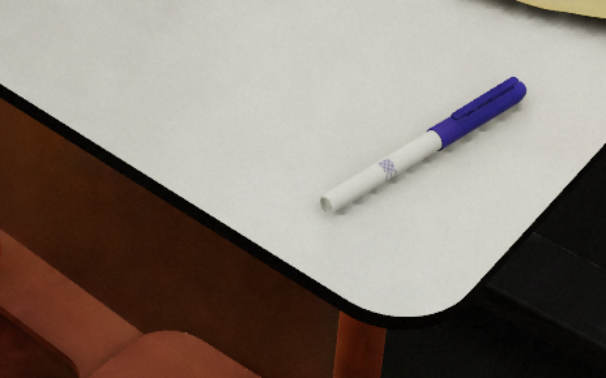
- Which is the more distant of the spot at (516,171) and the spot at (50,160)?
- the spot at (50,160)
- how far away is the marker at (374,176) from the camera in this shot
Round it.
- 1.3 metres
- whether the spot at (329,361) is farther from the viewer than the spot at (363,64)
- yes
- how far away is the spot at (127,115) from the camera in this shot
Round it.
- 1.3 metres
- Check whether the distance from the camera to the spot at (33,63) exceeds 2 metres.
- no
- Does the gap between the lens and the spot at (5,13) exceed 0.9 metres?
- yes
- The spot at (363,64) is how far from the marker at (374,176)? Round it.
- 0.1 metres
